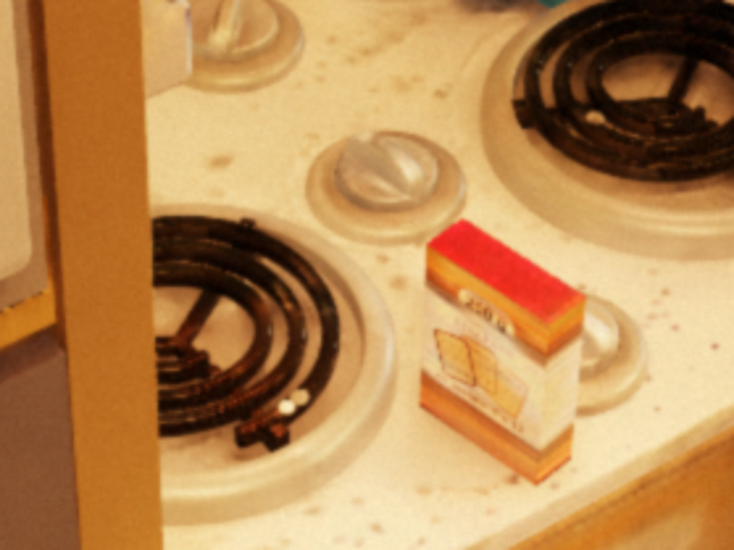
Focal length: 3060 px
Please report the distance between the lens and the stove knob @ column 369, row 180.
1.022 m.
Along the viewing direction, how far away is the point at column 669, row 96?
1.055 m.
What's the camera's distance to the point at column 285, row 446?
0.935 m.
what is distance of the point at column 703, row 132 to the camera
1.044 m.
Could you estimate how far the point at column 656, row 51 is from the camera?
1.070 m.
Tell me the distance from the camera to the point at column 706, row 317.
0.994 m.
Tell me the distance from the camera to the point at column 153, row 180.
1.037 m.
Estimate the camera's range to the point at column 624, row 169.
1.020 m.
